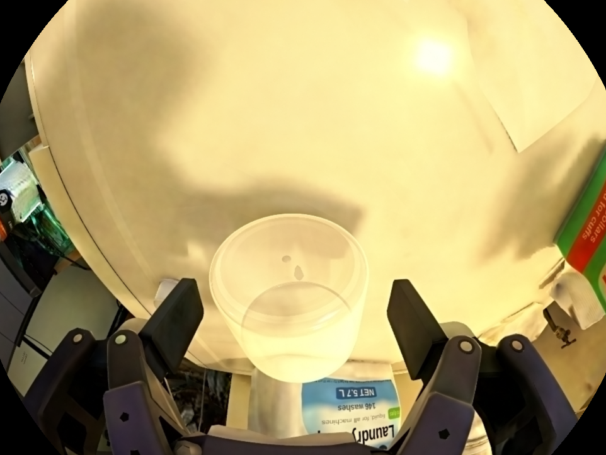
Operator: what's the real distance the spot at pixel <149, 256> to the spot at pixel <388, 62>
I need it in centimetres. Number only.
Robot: 17.4
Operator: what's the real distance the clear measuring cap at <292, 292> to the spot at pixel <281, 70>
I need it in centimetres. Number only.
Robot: 7.5
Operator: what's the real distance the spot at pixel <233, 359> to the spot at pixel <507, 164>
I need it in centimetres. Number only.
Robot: 38.9
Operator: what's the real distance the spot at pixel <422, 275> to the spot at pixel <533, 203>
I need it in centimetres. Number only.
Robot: 9.6
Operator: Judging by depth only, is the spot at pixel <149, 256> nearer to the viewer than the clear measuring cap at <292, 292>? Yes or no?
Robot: no
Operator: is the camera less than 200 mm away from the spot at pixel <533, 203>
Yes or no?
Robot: yes
